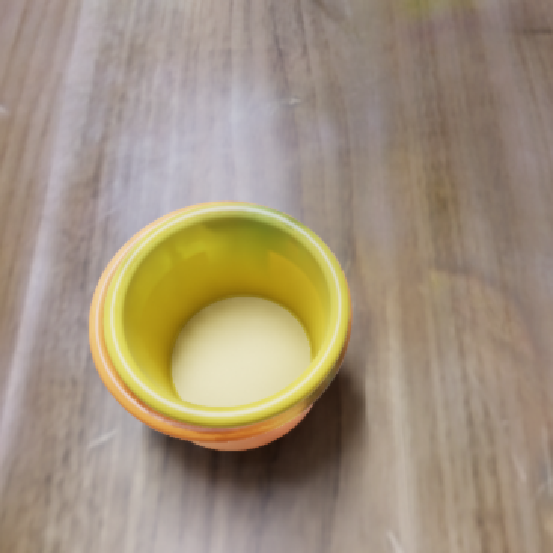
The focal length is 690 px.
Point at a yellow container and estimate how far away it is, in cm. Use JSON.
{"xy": [219, 293], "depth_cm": 19.3}
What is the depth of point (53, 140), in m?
0.230
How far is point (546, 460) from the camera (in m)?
0.184
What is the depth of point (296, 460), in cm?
18.4
